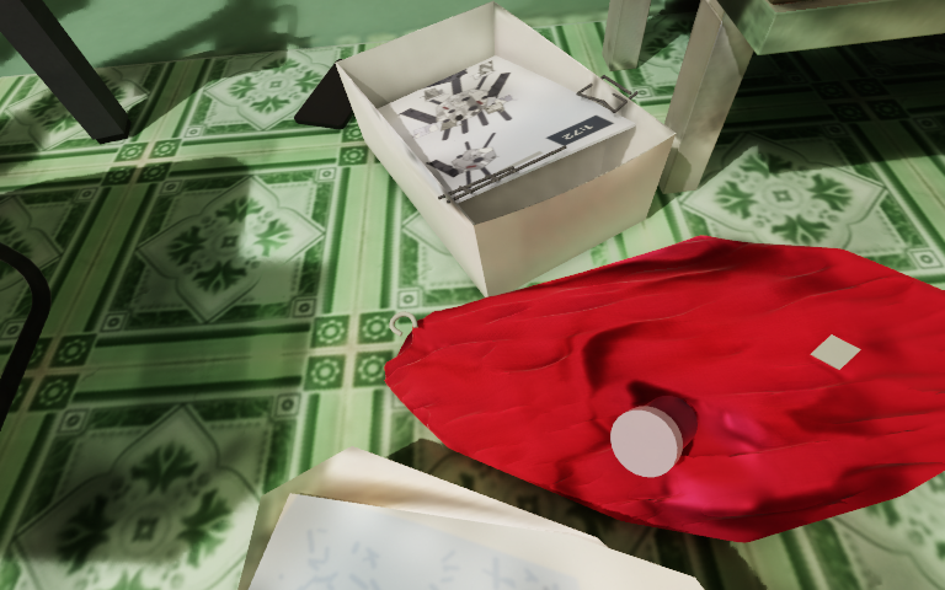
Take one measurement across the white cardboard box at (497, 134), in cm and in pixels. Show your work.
Actual span ≈ 23.8 cm
Edge pixels: (410, 202), (585, 67)
Span in pixels = √((585 − 410)² + (202 − 67)²) = 221 px
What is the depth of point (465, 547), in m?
0.31
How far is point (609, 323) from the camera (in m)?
0.43
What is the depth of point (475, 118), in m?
0.56
